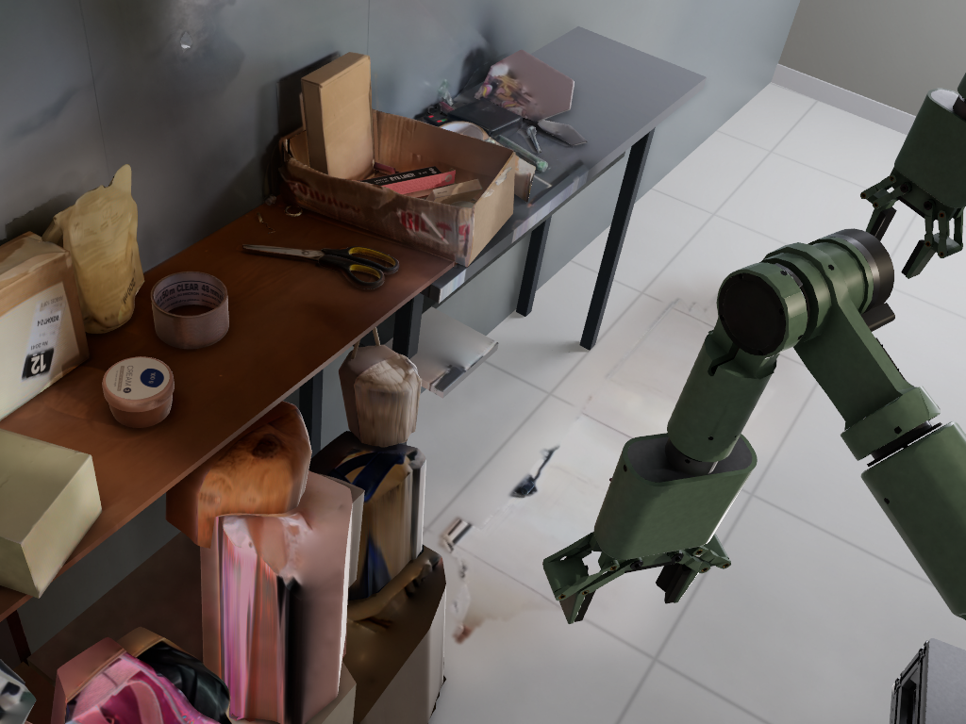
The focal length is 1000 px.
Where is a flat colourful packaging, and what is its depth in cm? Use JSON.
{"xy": [530, 81], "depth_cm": 175.8}
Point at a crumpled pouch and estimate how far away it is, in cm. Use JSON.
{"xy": [93, 226], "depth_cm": 110.3}
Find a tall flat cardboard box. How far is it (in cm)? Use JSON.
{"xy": [339, 111], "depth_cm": 136.4}
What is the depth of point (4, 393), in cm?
105.1
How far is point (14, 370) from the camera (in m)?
1.05
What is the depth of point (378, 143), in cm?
148.5
